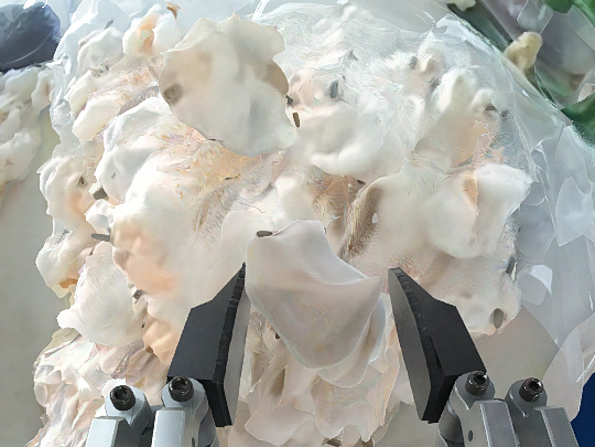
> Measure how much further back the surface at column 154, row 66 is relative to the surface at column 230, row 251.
The gap is 0.150 meters.
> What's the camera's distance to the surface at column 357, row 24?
It's roughly 0.284 meters from the lens.
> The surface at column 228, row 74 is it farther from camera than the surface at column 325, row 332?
yes
